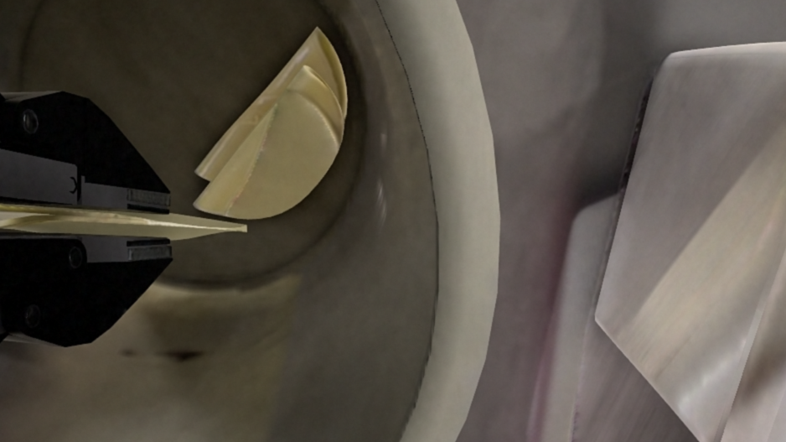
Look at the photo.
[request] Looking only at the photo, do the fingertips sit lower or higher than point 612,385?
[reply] higher
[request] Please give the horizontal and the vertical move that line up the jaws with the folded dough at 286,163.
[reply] 0.4 inches right; 1.2 inches up
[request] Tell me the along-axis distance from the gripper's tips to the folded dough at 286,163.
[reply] approximately 4.8 inches
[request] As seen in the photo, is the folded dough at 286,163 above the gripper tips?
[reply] yes
